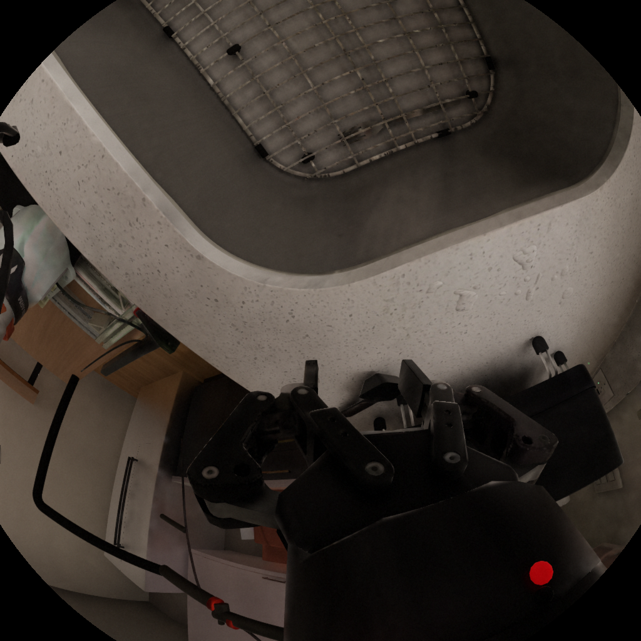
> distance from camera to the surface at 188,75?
Around 19.7 cm.
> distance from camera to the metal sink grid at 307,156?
Around 30.1 cm.
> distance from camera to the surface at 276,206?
Around 28.9 cm.
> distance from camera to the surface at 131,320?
Around 42.1 cm.
